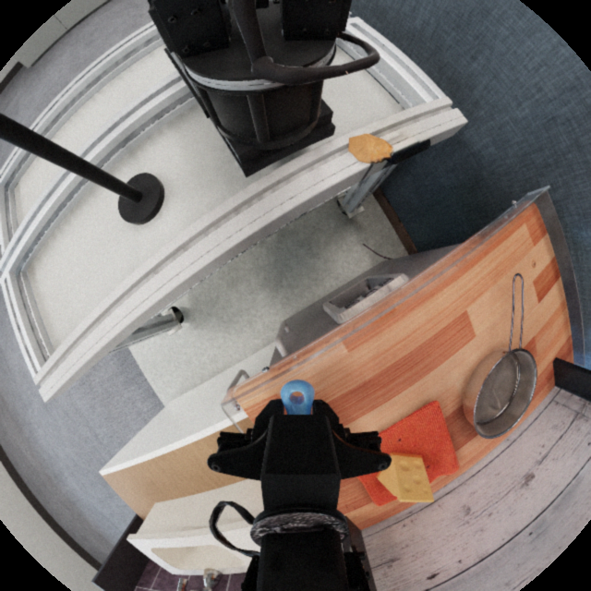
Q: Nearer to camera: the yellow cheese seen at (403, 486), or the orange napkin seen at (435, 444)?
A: the yellow cheese
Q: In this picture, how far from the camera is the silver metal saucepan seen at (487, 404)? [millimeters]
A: 208 mm
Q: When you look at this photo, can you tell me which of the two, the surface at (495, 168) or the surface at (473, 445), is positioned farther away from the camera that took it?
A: the surface at (495, 168)
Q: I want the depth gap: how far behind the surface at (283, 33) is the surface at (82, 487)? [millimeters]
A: 736 mm
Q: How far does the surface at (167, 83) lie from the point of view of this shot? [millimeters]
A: 197 mm
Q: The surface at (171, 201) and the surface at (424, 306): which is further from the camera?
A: the surface at (171, 201)
